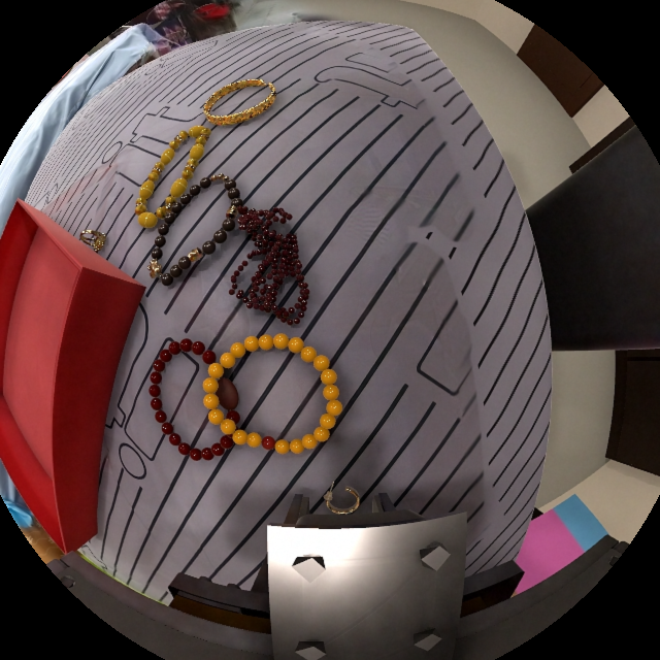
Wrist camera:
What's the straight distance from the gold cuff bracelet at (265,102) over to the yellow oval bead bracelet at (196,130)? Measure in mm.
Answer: The segment joining the gold cuff bracelet at (265,102) and the yellow oval bead bracelet at (196,130) has a length of 55 mm.
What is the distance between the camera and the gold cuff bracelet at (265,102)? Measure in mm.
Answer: The gold cuff bracelet at (265,102) appears at a camera distance of 128 mm.
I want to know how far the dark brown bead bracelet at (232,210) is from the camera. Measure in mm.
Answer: Seen from the camera, the dark brown bead bracelet at (232,210) lies at a depth of 121 mm.
